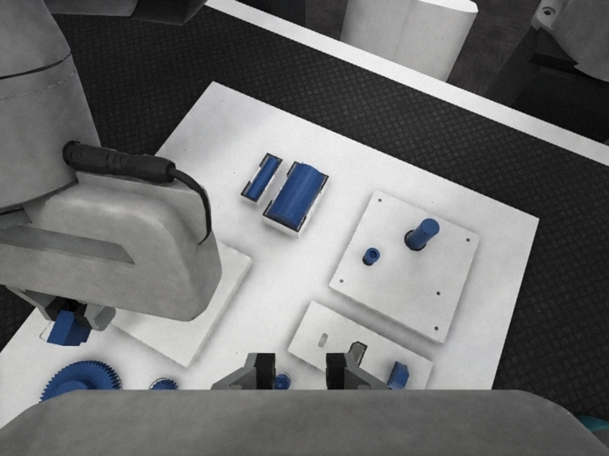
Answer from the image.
1. Would the gripper still be short of the thin blue rod after advancing 80 millimetres in the direction it points? Write 1 for yes and 0 for no.
1
2. so is the blue block at (67, 332) left of the tool tip or what
Write 1 for yes and 0 for no.
1
3. Distance of the large blue cylinder at (298, 199) from the gripper fingertips, in millimeters? Digits only.
154
4. Tool tip moves 90 millimetres along its heading. Still short of the small blue block at (401, 370) afterwards? Write 1 for yes and 0 for no.
0
5. Which is nearer the gripper: pixel (163, 77), or pixel (242, 103)?
pixel (242, 103)
6. Looking at the image, how far left or right of the fingertips is the small blue block at (401, 370), in millimeters?
right: 78
